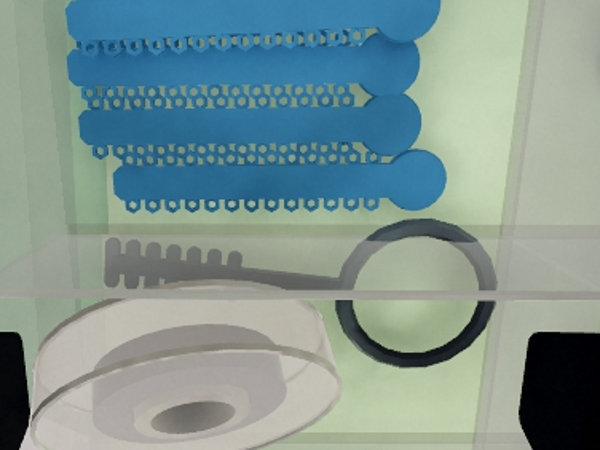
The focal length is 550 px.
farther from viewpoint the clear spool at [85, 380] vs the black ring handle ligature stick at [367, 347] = the black ring handle ligature stick
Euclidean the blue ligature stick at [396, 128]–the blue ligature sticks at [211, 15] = 0.036 m
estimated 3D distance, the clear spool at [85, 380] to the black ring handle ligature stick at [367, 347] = 0.056 m
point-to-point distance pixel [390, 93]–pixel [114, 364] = 0.063 m
